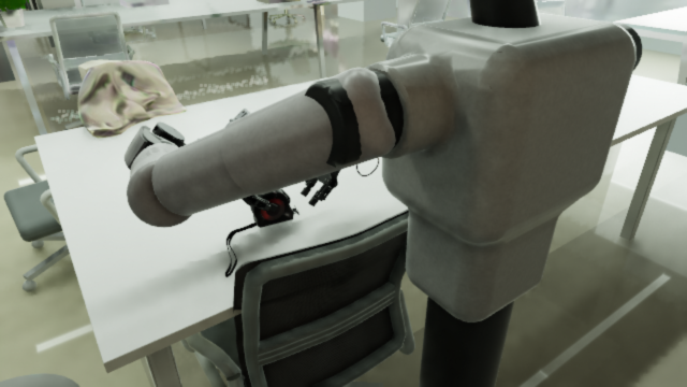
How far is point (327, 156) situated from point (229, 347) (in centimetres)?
88.7

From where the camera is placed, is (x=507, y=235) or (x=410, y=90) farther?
(x=507, y=235)

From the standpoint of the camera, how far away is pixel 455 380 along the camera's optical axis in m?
0.736

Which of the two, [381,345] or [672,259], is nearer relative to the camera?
[381,345]

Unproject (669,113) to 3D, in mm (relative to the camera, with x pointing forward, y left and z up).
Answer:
(1731, -1218, 299)

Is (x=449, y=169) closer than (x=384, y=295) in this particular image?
Yes

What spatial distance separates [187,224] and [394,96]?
0.819m

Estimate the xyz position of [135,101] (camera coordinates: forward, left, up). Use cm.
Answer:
(173.4, 77.8, 34.4)

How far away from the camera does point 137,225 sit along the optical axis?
1.116 metres

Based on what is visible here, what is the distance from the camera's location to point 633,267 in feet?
7.000

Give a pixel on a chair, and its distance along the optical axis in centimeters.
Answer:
(33, 215), 191.4 centimeters

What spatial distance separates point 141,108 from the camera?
5.654ft

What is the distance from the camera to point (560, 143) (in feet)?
1.632

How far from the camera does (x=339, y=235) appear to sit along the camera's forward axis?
1.065m

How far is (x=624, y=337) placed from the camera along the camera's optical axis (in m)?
1.771

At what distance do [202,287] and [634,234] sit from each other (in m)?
2.243

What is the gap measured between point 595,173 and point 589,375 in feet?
4.430

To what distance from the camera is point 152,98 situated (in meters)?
1.785
